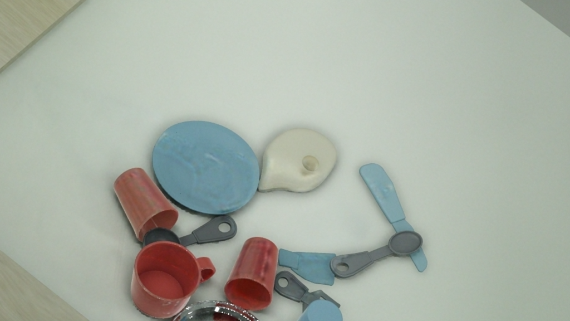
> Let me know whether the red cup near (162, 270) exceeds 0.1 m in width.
no
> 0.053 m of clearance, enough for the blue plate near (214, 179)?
no
